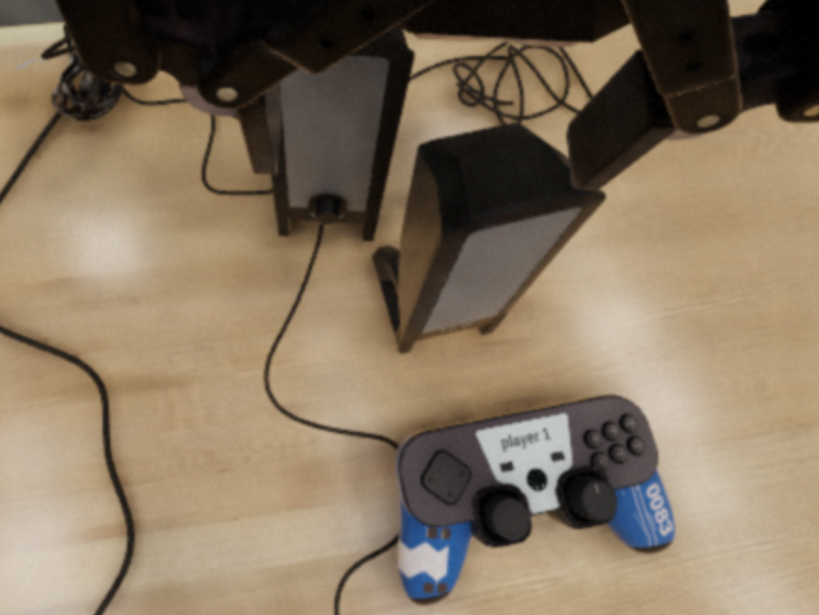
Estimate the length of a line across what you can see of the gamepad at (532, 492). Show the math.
Real span ≈ 14.0 cm
Endpoints: (400, 523), (658, 463)
Apparent span = √((658 − 400)² + (523 − 463)²) = 265 px
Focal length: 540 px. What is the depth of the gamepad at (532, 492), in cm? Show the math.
Depth = focal length × real span / apparent span = 540 × 14.0 / 265 = 28.5 cm
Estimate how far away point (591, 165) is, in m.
0.14
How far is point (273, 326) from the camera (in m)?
0.34
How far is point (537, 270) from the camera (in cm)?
25.2
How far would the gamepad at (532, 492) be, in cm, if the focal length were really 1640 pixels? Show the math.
Depth = focal length × real span / apparent span = 1640 × 14.0 / 265 = 86.6 cm
